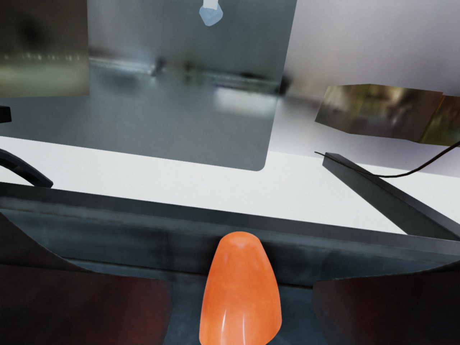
1. How far off is the surface at (x=204, y=239) from the hand's fingertips? Tell me briefly.
Close to 0.027 m.
2. Where does the surface at (x=225, y=219) sit relative to the end effector, in its frame, along all three axes? Reply in plain English.
0.008 m to the left, 0.022 m up and 0.024 m forward to reach the surface at (x=225, y=219).
3. can u tell if the surface at (x=343, y=228) is left or right of gripper
Tell me briefly.
Right, I think.
4. Determine if the end effector, advanced 0.066 m along its pointing direction, would still be short of the surface at (x=343, y=228). Yes or no?
No.
5. Do the fingers need to come up or go down in the wrist cam's view to aim at the surface at (x=343, y=228)? Answer in a sentence.
Move up in the image.
